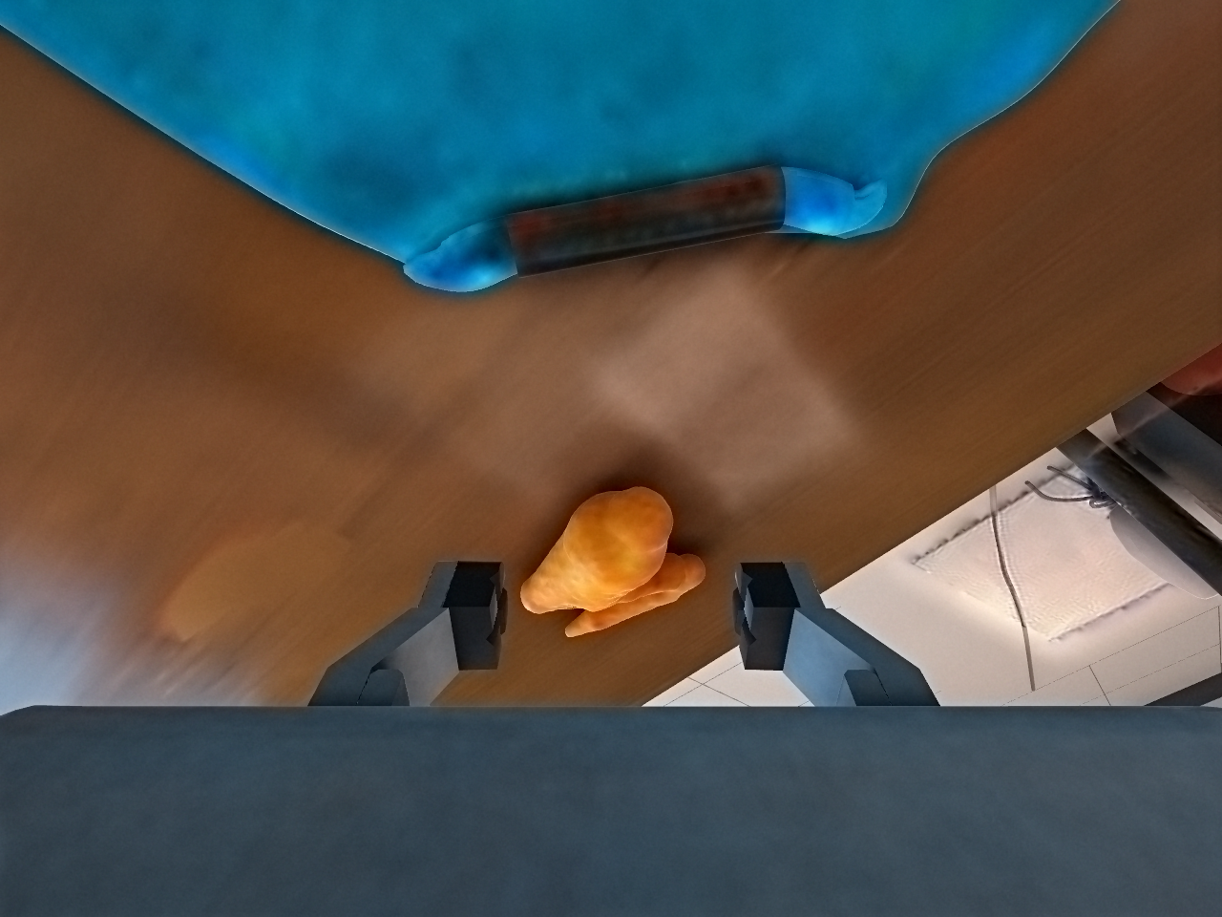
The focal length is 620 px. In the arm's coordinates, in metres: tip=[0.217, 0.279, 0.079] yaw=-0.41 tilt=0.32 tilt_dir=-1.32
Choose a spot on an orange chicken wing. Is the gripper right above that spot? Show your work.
Orange chicken wing: at (629, 568)
Spot straight below the gripper: (609, 539)
Error right in the picture ≈ 0.005 m
Error up in the picture ≈ -0.007 m
Picture right, in the arm's axes = (cos(yaw), sin(yaw)) = (cos(-0.41), sin(-0.41)) = (0.917, -0.399)
Picture up, in the arm's axes = (-sin(yaw), cos(yaw)) = (0.399, 0.917)
Move = error right * picture right + error up * picture up = 0.005 * (0.917, -0.399) + (-0.007) * (0.399, 0.917) = (0.002, -0.008) m
Goal = tip + move = (0.217, 0.279) + (0.002, -0.008) = (0.219, 0.271) m
Distance to move = sqrt(0.002^2 + (-0.008)^2) = 0.008 m
Lined up (within 0.02 m)? 0.008 < 0.02, so yes
